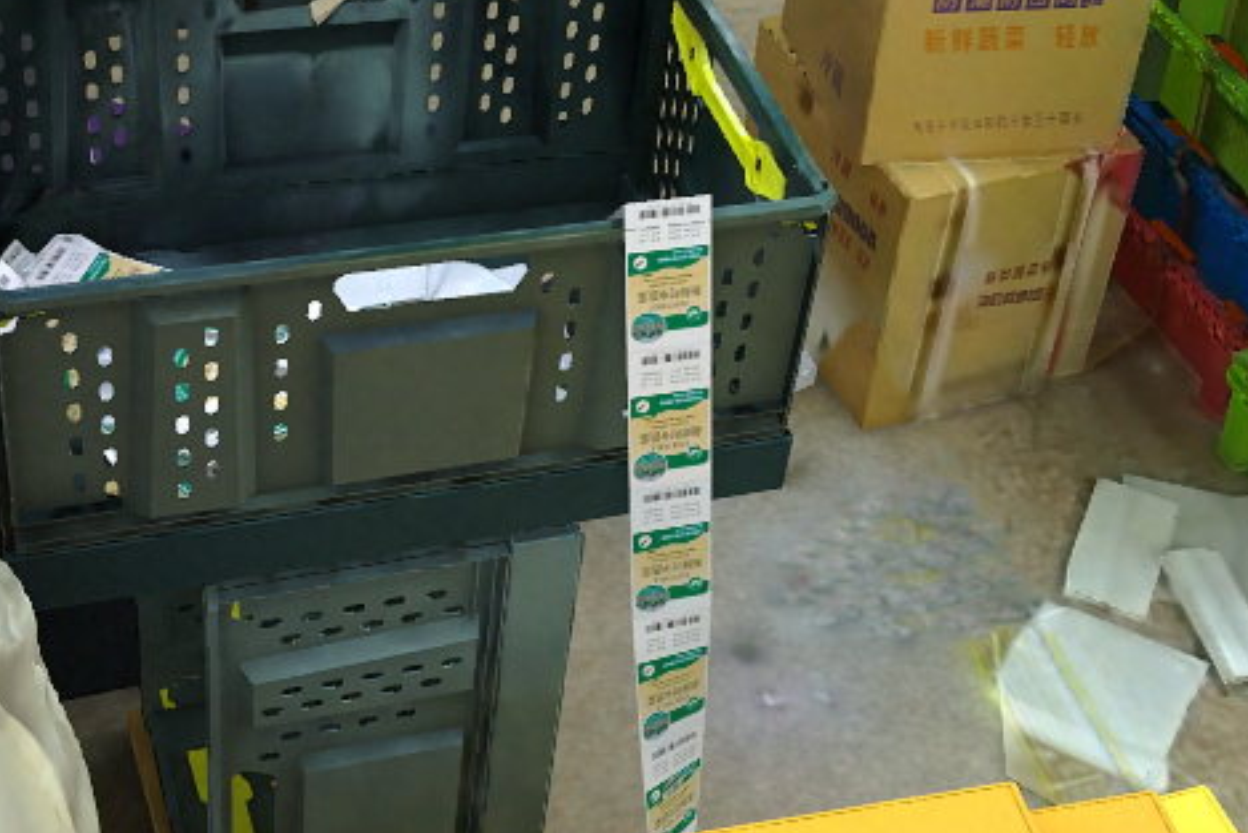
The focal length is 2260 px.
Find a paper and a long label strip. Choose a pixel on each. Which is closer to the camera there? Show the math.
Paper: pixel (1094, 674), depth: about 256.2 cm
Long label strip: pixel (653, 464), depth: about 165.2 cm
Depths: 165.2 < 256.2
Closer to the camera: long label strip
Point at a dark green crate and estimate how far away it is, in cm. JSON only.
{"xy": [432, 384], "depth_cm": 159.5}
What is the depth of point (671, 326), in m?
1.608
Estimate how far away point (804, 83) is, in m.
2.786
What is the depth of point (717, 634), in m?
2.541
